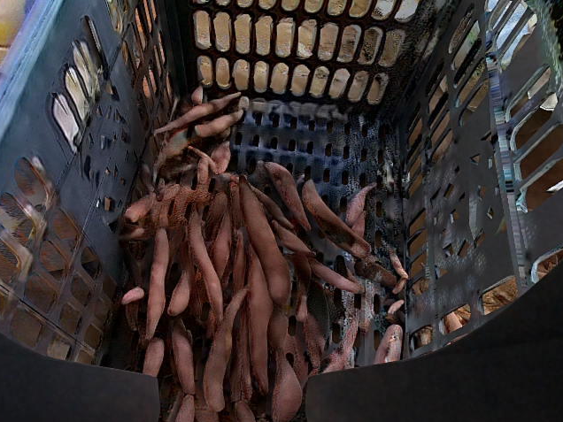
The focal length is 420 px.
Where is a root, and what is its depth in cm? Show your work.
Pixel: (278, 290)
Endpoints: (240, 174), (286, 302)
Size in the image = √((286 - 240)² + (302 - 174)²) = 136 px
True size ≈ 13.1 cm
Depth = focal length × true size / size in the image = 420 × 13.1 / 136 = 40.5 cm
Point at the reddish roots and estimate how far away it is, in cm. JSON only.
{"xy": [308, 293], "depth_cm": 42.7}
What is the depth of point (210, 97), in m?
0.576
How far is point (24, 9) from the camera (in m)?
0.302
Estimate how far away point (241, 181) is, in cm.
40.5
